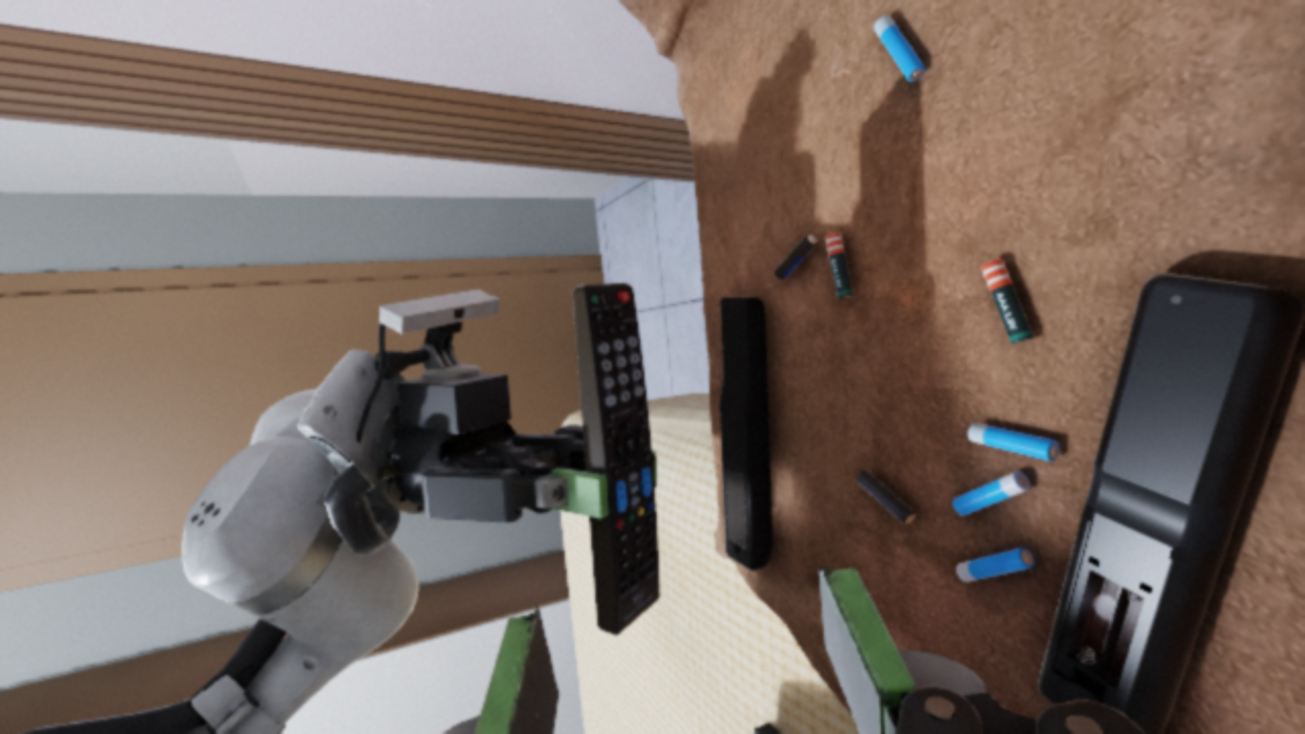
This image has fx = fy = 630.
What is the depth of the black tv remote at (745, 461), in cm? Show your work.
Physical size ~ 22.8 cm
Opposite edges: (740, 295), (749, 570)
Size in pixels = sqrt((749 - 740)**2 + (570 - 295)**2) = 275 px
Depth = focal length * physical size / size in pixels = 630 * 22.8 / 275 = 52.2 cm
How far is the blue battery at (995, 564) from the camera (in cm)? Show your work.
Physical size ~ 4.4 cm
Opposite edges: (956, 573), (1033, 556)
Size in pixels = sqrt((1033 - 956)**2 + (573 - 556)**2) = 79 px
Depth = focal length * physical size / size in pixels = 630 * 4.4 / 79 = 35.1 cm
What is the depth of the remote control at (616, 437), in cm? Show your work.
Physical size ~ 19.8 cm
Opposite edges: (605, 283), (631, 623)
Size in pixels = sqrt((631 - 605)**2 + (623 - 283)**2) = 341 px
Depth = focal length * physical size / size in pixels = 630 * 19.8 / 341 = 36.6 cm
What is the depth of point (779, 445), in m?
0.509
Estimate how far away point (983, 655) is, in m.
0.361
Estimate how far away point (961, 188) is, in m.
0.342
